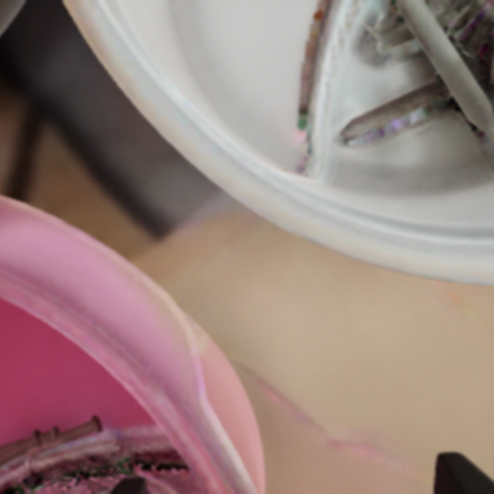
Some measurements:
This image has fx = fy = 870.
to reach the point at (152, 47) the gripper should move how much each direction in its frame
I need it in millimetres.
Left: 22 mm, up: 42 mm, forward: 67 mm.

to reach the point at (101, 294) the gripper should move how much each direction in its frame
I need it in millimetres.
Left: 23 mm, up: 28 mm, forward: 7 mm.

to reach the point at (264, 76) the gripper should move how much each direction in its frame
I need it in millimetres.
Left: 2 mm, up: 30 mm, forward: 90 mm.

